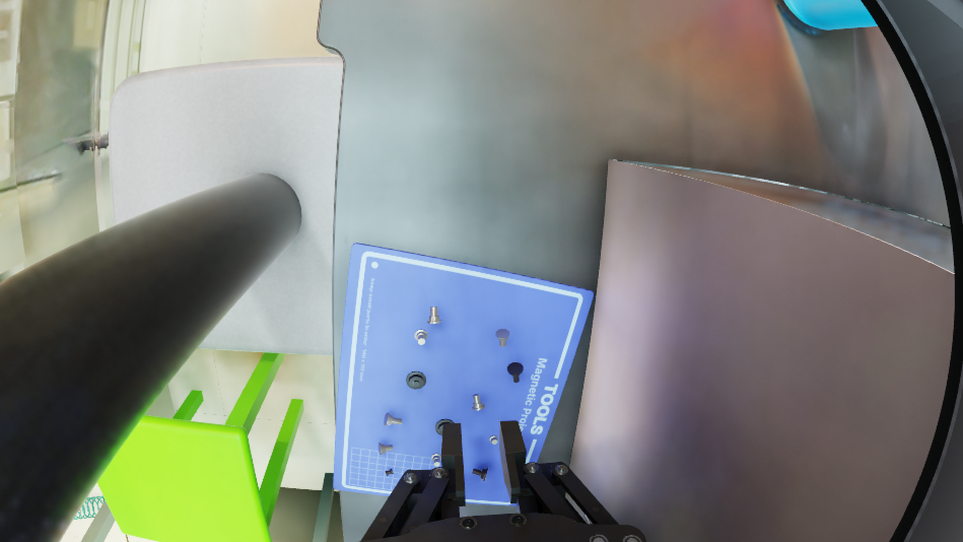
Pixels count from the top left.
To face the spot at 758,26 head-on, the hand should translate 14.3 centimetres right and 18.9 centimetres up.
To be level with the spot at 758,26, the gripper must still advance 5.8 centimetres.
The off-center distance of the spot at 397,157 from the gripper centerline is 3.3 centimetres left.
